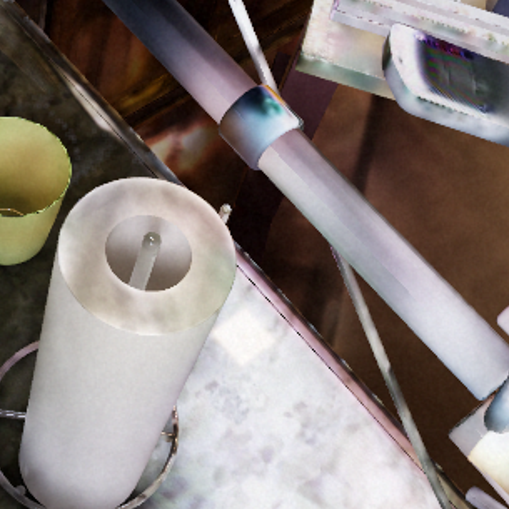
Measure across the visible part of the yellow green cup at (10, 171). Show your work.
Physical span ≈ 9.7 cm
Edge pixels: (0, 116), (28, 258)
Span in pixels = √((28 - 0)² + (258 - 116)²) = 145 px
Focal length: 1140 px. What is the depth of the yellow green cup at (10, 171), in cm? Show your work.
Distance = focal length × physical span / span in pixels = 1140 × 9.7 / 145 = 76.3 cm
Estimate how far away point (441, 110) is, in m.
1.063
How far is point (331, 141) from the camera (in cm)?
207.1
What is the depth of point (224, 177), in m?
1.984
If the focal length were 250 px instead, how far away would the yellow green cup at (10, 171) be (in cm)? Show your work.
Distance = focal length × physical span / span in pixels = 250 × 9.7 / 145 = 16.7 cm
